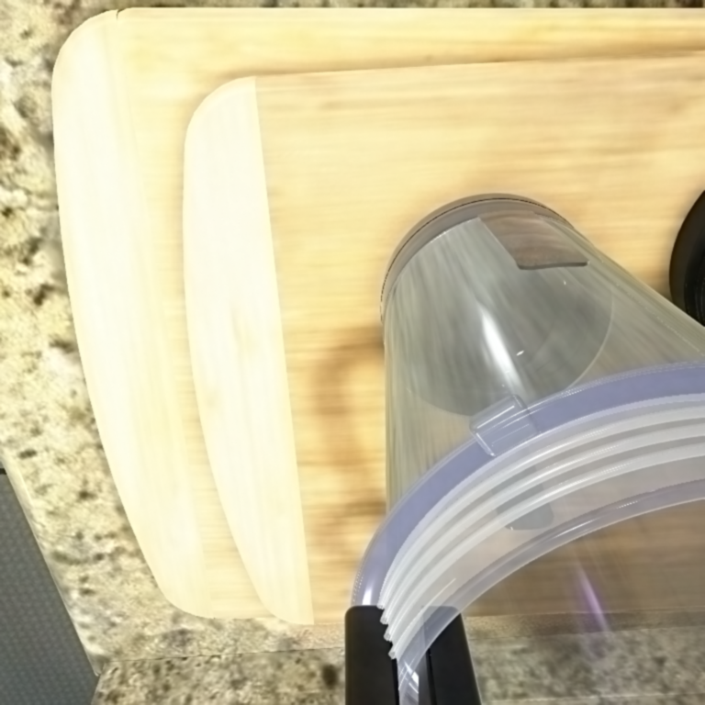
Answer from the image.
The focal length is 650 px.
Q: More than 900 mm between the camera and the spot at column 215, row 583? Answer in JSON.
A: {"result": false}
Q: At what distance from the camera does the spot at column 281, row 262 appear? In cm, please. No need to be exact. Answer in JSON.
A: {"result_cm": 26}
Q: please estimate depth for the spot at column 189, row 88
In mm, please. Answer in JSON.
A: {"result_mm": 239}
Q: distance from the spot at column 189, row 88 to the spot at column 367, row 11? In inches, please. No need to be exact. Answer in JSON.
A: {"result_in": 3}
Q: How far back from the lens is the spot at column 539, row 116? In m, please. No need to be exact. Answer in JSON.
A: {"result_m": 0.23}
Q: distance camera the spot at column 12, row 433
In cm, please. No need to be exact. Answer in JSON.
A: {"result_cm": 34}
